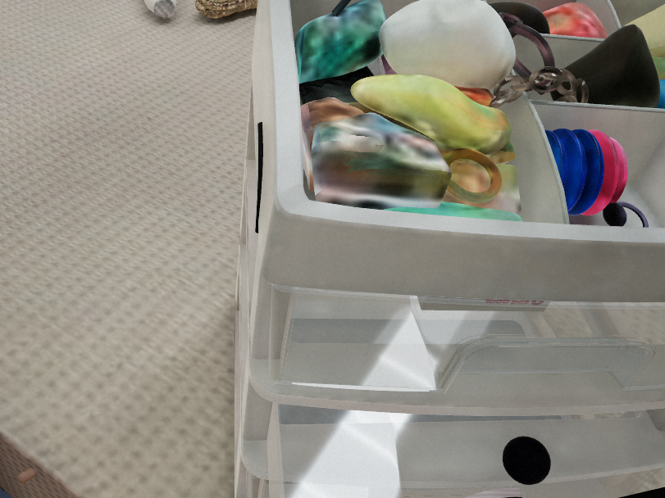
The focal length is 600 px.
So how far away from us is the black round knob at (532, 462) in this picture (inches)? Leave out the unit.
10.2

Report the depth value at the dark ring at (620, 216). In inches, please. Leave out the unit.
8.1

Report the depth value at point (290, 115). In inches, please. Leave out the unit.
7.0

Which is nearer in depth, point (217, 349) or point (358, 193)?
point (358, 193)

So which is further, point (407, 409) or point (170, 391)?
point (170, 391)

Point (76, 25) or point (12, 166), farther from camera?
point (76, 25)

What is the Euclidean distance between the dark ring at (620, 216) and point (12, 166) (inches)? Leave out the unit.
17.7

